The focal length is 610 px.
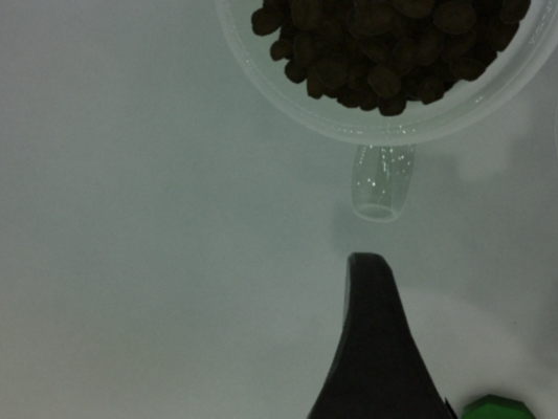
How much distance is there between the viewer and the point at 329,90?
0.174 metres

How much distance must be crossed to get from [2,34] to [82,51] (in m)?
0.047

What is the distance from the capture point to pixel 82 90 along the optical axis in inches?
11.37

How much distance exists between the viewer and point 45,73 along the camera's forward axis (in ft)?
0.965

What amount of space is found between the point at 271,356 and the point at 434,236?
0.332ft

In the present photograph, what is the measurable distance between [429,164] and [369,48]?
86 millimetres

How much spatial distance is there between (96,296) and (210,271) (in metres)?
0.074

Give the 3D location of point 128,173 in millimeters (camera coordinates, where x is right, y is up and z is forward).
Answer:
(-72, 17, 293)

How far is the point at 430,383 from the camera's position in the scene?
0.074 meters

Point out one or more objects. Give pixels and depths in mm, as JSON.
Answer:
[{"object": "bean", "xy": [383, 75], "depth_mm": 160}]

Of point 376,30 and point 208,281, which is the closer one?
point 376,30

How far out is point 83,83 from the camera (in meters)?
0.287

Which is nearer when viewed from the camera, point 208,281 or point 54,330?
point 208,281

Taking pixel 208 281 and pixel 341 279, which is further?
pixel 208 281

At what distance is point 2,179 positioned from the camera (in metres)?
0.325

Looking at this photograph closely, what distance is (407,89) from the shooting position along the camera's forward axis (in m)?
0.167

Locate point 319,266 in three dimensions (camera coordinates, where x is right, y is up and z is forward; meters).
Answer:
(0.018, -0.025, 0.268)

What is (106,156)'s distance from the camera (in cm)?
29.5
